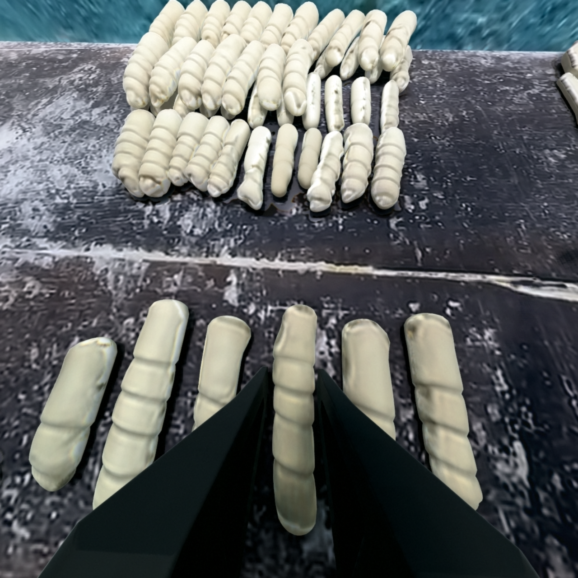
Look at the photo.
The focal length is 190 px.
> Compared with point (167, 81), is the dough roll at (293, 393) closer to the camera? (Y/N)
Y
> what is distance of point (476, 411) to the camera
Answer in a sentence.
From the viewpoint of this photo, point (476, 411) is 10.4 cm away.
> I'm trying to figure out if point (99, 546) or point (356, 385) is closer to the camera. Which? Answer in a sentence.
Checking point (99, 546) against point (356, 385), the one with less depth is point (99, 546).
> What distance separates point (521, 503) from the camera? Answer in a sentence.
From the viewpoint of this photo, point (521, 503) is 9.0 cm away.
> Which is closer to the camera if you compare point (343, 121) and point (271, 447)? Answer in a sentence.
Between point (343, 121) and point (271, 447), the one closer to the camera is point (271, 447).
